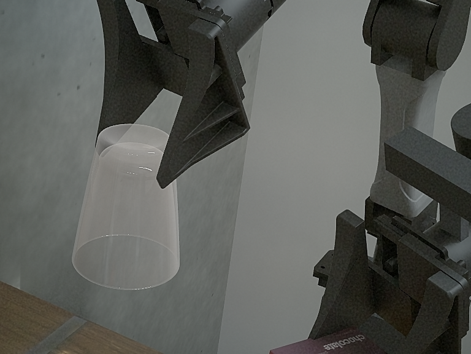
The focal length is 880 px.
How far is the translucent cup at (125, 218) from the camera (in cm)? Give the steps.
True span ≈ 12.3 cm
Edge pixels: (125, 124), (125, 289)
Span in pixels = 289 − 124 = 165 px
Distance from the camera = focal length × true span ÷ span in pixels = 880 × 12.3 ÷ 165 = 65.6 cm
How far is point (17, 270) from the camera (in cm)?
127.1
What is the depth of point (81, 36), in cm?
123.5
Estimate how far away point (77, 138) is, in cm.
130.5
